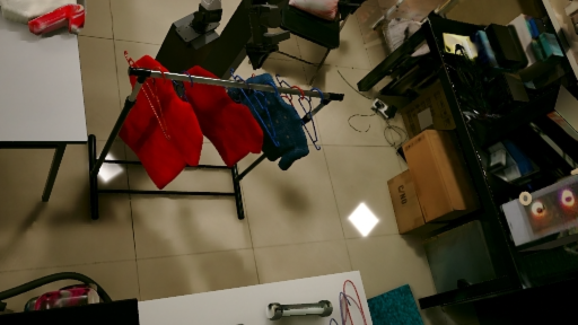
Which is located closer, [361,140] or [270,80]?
[270,80]

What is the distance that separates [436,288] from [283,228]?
1.066 metres

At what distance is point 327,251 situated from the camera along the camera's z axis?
2.873 metres

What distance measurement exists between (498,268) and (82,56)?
2.470m

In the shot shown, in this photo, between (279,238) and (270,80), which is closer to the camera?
(270,80)

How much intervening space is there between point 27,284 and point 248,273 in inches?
39.17

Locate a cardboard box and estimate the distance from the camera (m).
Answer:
(430,159), 2.955 m

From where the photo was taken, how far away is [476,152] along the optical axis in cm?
265.8

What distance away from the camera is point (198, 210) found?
2.591m

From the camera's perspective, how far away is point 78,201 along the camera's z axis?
2327mm

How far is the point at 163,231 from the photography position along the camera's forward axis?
246.1 cm

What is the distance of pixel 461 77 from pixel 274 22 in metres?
1.499

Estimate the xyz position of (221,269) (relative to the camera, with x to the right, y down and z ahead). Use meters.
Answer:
(-0.329, 0.523, 2.530)

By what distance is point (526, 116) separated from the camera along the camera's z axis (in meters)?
2.499

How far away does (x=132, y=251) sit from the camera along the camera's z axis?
7.729 ft

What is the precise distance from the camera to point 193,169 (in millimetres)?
2669

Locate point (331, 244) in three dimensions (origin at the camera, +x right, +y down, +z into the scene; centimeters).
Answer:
(23.8, 46.1, 290.2)

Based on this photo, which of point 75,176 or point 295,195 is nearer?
point 75,176
